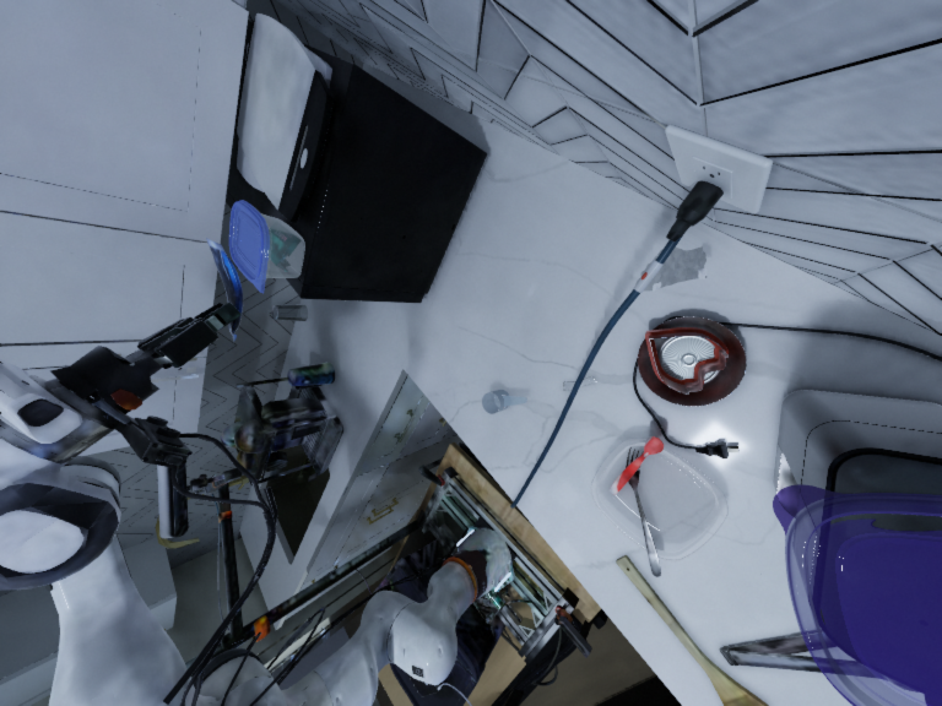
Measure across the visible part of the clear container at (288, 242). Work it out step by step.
Real span ~ 10.6 cm
Opposite edges: (281, 220), (287, 278)
Span in pixels = sqrt((287 - 281)**2 + (278 - 220)**2) = 58 px
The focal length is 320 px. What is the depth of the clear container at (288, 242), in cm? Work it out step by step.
Depth = focal length * real span / span in pixels = 320 * 10.6 / 58 = 58.5 cm
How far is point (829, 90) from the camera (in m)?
0.139
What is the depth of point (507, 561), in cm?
91.9
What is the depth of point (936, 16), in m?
0.095
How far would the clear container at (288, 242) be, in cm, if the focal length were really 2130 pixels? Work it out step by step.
Depth = focal length * real span / span in pixels = 2130 * 10.6 / 58 = 389.3 cm
